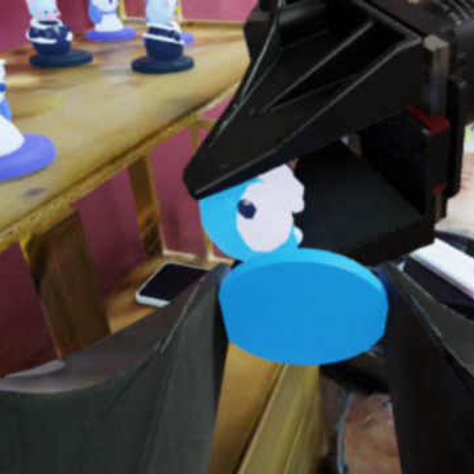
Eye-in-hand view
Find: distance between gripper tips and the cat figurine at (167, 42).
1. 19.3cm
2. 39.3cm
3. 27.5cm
3

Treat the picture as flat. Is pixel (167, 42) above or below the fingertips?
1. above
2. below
1

